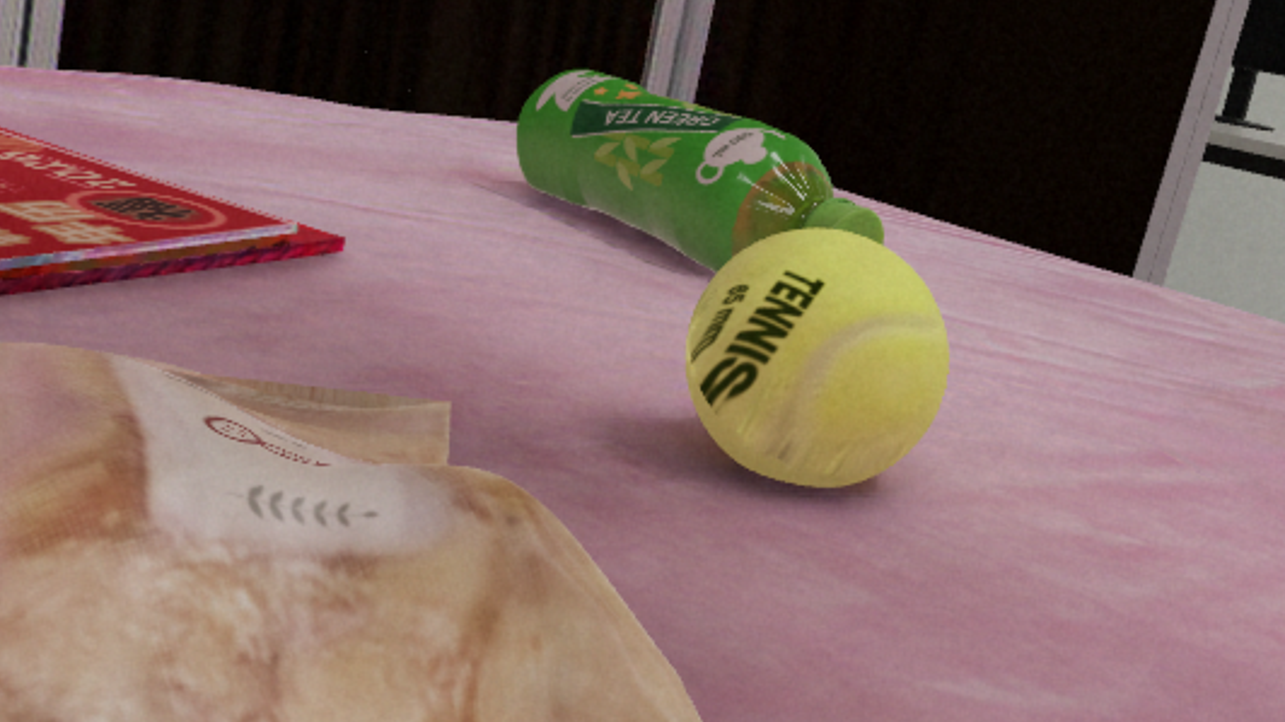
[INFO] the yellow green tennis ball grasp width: 2.6 inches.
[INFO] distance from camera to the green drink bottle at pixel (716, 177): 25.9 inches.
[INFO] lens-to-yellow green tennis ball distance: 15.1 inches.
